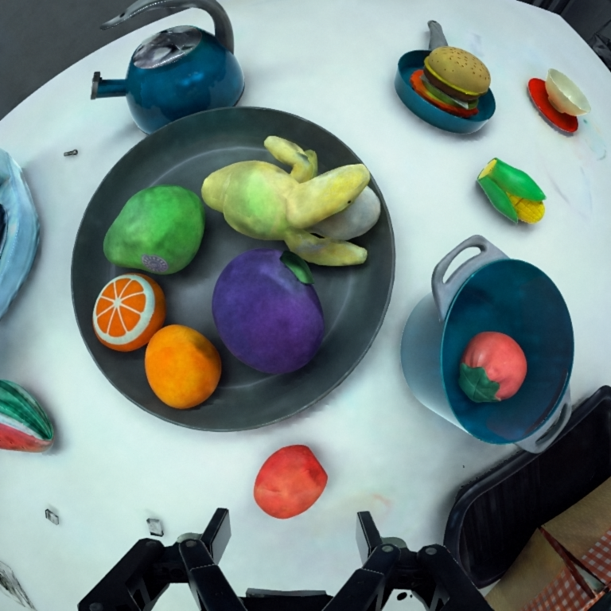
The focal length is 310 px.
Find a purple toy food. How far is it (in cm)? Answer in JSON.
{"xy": [254, 300], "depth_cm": 16.7}
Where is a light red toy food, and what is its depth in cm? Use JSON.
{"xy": [281, 480], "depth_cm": 17.2}
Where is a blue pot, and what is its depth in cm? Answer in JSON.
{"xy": [496, 282], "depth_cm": 19.9}
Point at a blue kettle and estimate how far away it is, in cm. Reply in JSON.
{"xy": [157, 92], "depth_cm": 19.3}
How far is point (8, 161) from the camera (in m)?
0.20
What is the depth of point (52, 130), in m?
0.25
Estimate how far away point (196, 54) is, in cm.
18.2
